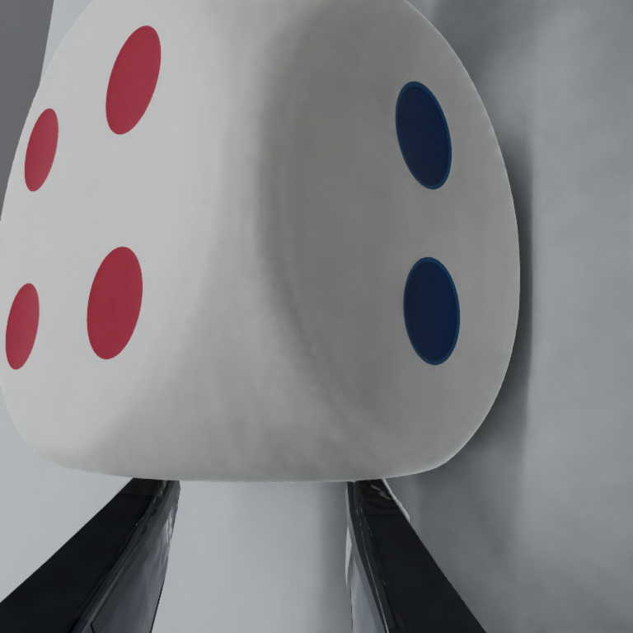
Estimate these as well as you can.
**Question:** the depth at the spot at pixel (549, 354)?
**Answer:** 0.115 meters

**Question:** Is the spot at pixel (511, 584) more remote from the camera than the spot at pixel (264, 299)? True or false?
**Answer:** True

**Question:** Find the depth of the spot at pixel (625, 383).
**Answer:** 0.104 meters

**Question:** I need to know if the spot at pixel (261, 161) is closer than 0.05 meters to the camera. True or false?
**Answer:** False

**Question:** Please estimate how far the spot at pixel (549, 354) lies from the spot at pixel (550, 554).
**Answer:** 0.040 meters

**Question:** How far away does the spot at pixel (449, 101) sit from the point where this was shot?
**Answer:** 0.097 meters

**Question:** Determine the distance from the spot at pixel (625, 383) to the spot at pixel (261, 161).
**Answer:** 0.085 meters

